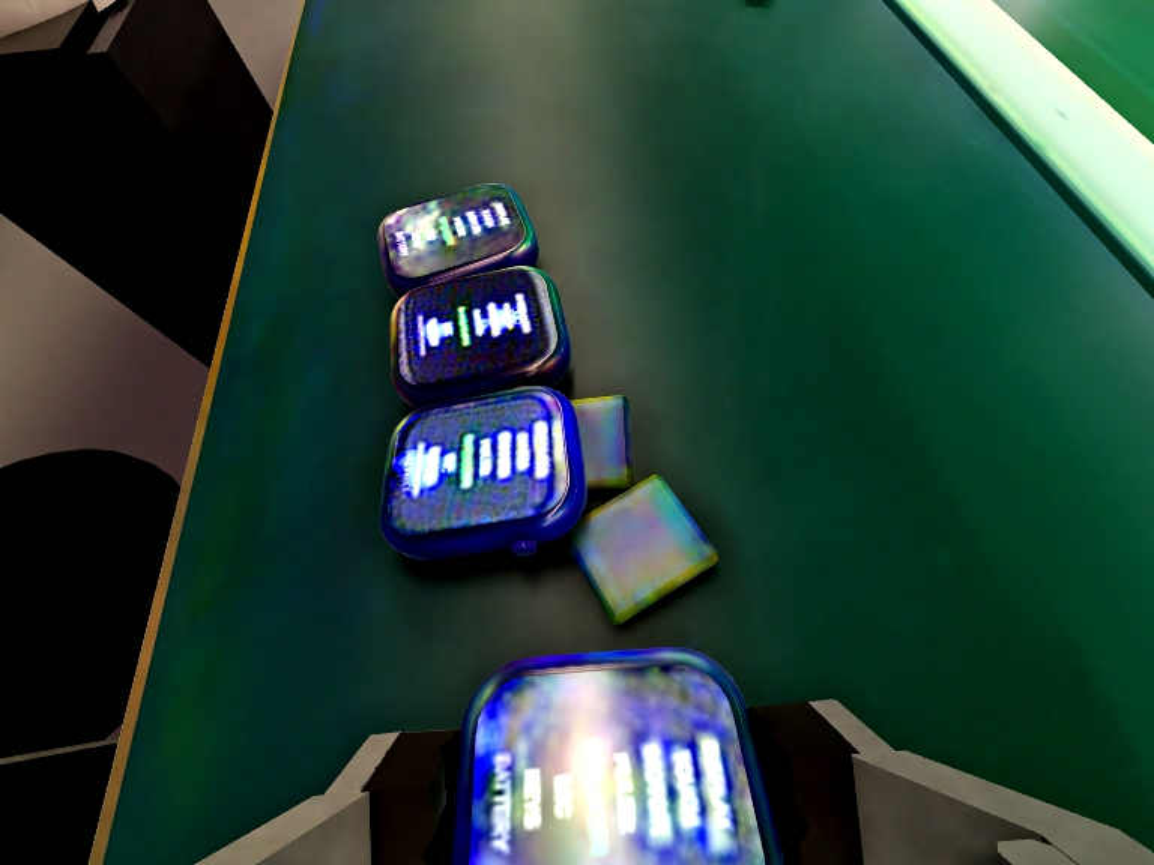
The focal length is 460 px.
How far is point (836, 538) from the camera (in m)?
0.116
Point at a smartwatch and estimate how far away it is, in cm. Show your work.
Pixel: (471, 347)
Opposite edges: (390, 349), (566, 321)
Span in the image = sqrt((566 - 390)^2 + (349 - 321)^2) = 178 px
Real span ≈ 4.9 cm
Distance from the camera = focal length * real span / span in the image = 460 * 4.9 / 178 = 12.7 cm
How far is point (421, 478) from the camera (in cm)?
11.1
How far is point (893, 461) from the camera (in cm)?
12.5
